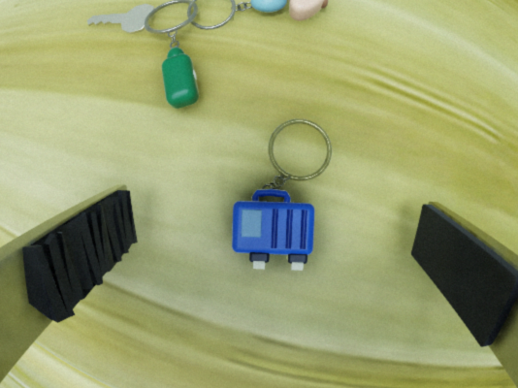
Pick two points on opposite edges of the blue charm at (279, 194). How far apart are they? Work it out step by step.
True span ≈ 5.5 cm
Edges: (266, 262), (294, 119)
Span in the image = √((294 - 266)² + (262 - 119)²) = 146 px
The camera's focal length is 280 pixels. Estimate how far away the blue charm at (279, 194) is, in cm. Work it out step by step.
Depth = focal length · true span / span in the image = 280 · 5.5 / 146 = 10.5 cm
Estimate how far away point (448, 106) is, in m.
0.107
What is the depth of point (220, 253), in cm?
10.5
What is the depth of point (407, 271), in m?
0.105
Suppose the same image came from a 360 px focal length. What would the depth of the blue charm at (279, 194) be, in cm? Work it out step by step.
Depth = focal length · true span / span in the image = 360 · 5.5 / 146 = 13.6 cm
